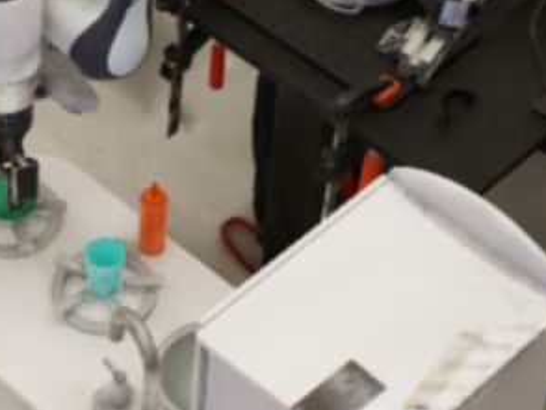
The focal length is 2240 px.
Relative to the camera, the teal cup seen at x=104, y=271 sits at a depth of 2.69 metres.
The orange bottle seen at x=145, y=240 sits 2.79 metres from the camera.
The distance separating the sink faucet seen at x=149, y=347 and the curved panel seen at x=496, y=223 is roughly 0.45 metres.
